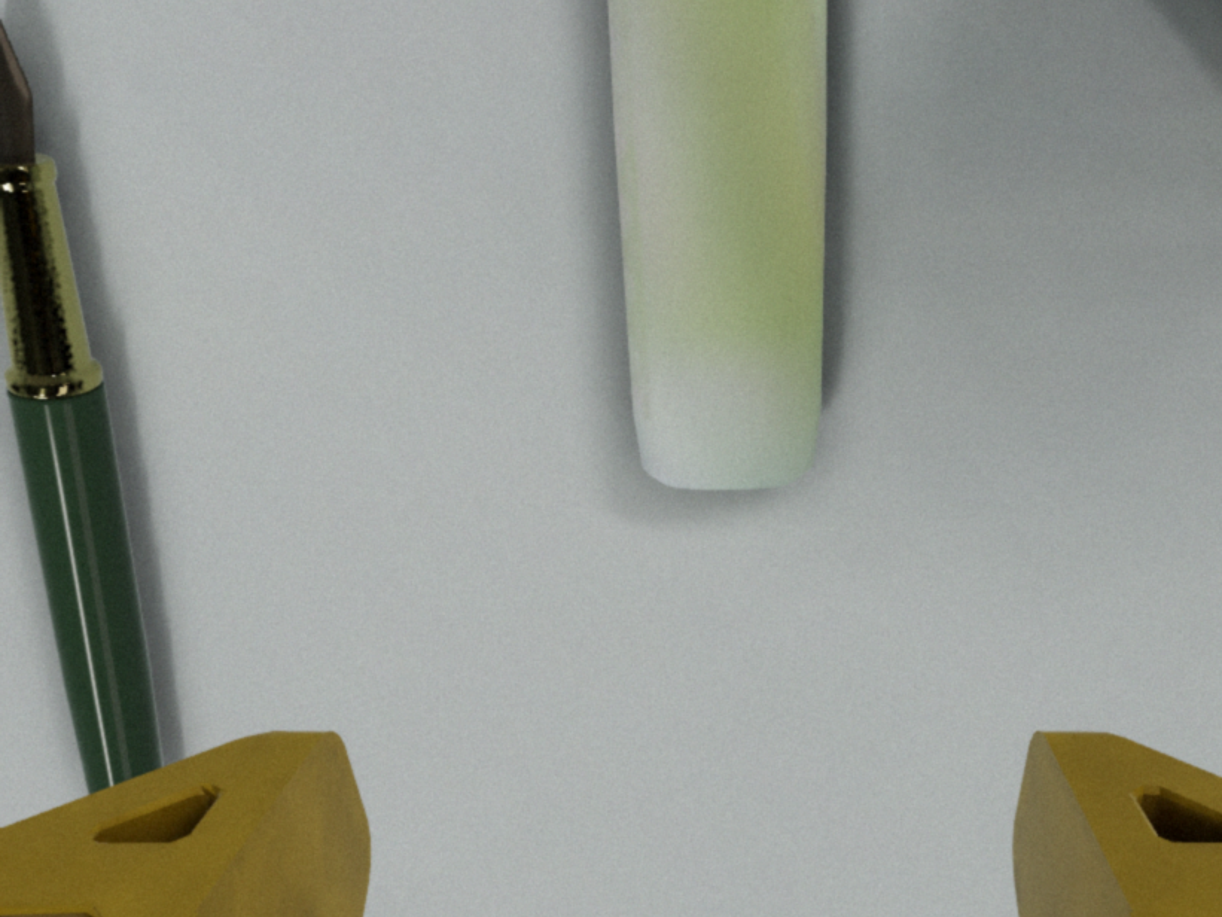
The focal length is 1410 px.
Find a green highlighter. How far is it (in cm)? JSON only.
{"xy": [755, 110], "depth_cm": 16.1}
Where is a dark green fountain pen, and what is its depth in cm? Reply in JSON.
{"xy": [66, 463], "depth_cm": 18.4}
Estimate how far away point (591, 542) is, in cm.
20.3
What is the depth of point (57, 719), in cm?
21.7
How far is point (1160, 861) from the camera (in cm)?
7.5
